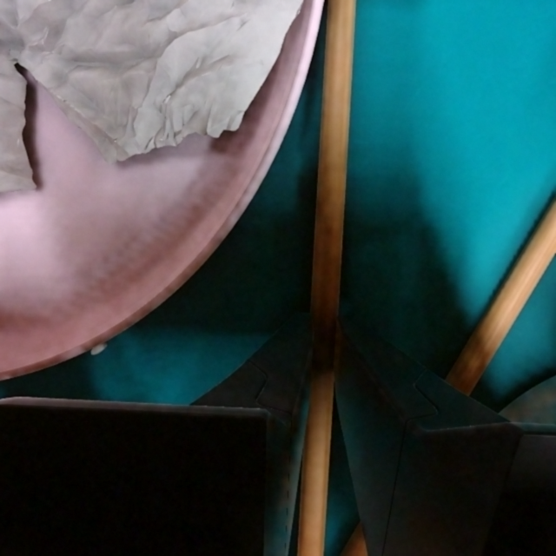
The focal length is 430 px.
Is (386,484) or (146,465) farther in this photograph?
(386,484)

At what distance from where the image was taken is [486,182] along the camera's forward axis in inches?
4.13

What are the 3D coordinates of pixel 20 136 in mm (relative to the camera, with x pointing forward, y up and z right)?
(97, 32, -58)

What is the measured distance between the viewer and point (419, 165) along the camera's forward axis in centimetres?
10.4

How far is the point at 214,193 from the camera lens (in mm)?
100

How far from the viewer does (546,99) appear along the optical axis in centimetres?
10.0

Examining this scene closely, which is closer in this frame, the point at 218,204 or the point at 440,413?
the point at 440,413

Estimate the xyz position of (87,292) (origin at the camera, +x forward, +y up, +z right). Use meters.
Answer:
(0.109, -0.004, -0.049)

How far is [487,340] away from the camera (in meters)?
0.108

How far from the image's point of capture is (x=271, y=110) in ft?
0.291

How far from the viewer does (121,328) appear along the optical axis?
0.300 ft

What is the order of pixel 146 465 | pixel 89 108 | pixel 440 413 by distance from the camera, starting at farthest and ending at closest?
1. pixel 89 108
2. pixel 440 413
3. pixel 146 465

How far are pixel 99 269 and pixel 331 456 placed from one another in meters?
0.083

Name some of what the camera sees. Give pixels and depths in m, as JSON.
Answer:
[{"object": "wooden chopstick", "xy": [465, 379], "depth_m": 0.110}]

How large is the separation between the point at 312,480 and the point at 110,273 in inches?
2.96

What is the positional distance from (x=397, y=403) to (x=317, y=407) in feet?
0.158

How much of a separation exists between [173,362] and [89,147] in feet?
0.195

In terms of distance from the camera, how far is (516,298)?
10.5 centimetres
